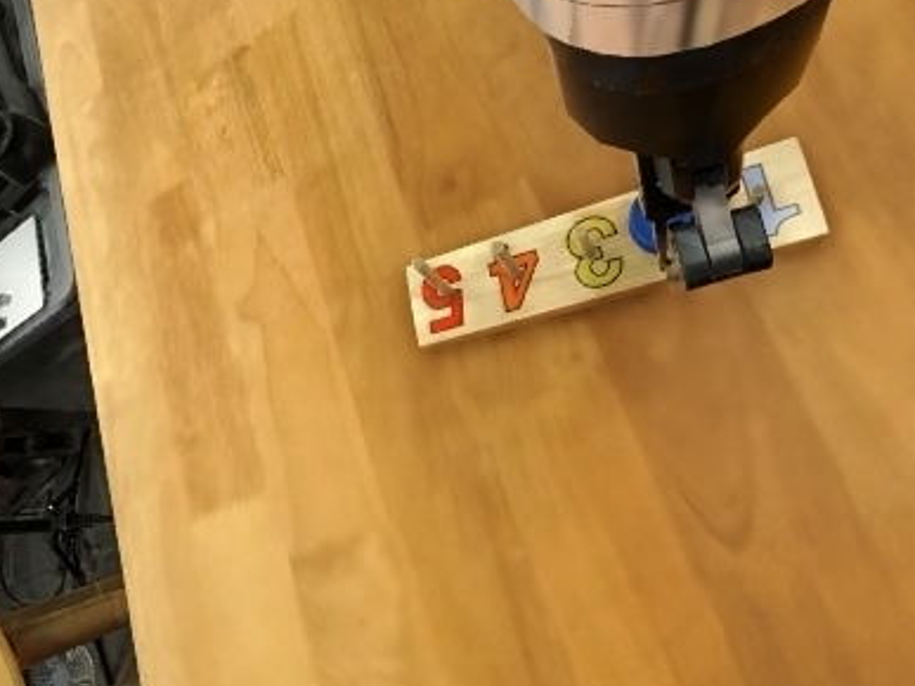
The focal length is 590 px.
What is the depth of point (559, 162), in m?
0.350
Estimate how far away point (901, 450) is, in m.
0.265
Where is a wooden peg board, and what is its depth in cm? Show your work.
Location: (575, 280)
Edges: (519, 229), (545, 319)
Size in pixels = sqrt((545 - 519)^2 + (319 - 229)^2) = 94 px
True size: about 5.6 cm
Distance from the camera = focal length * true size / size in pixels = 590 * 5.6 / 94 = 35.1 cm
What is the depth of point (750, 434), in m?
0.290
